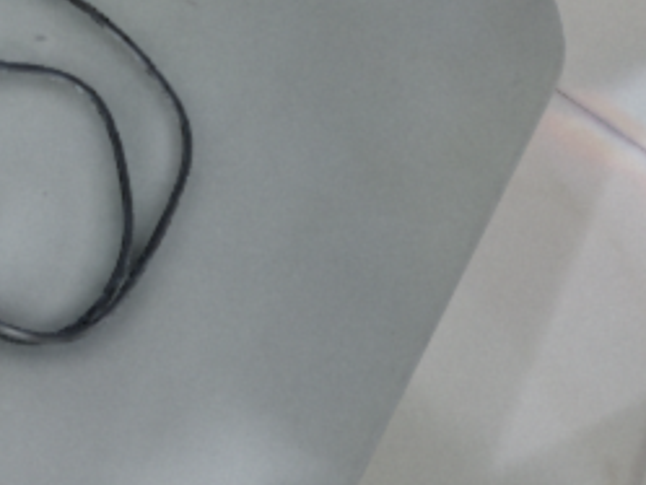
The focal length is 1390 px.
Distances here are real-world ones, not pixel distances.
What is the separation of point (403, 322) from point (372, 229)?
0.036m

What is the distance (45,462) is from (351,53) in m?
0.204

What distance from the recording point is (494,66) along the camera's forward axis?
561mm

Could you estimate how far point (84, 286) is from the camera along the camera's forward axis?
0.445 metres

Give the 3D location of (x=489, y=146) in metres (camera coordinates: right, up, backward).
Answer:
(0.063, 0.037, -0.542)

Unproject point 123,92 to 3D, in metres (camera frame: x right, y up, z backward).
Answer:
(-0.070, 0.053, -0.482)

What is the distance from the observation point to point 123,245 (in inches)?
17.87

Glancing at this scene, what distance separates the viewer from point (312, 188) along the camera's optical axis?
19.66 inches

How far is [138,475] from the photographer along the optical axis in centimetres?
42.8

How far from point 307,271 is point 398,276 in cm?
3.5

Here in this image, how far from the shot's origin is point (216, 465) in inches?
17.36

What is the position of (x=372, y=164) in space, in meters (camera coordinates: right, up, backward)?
(0.018, 0.029, -0.515)

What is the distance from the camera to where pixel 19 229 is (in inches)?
17.46

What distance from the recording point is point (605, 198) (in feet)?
5.189

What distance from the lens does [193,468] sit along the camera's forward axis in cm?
43.7
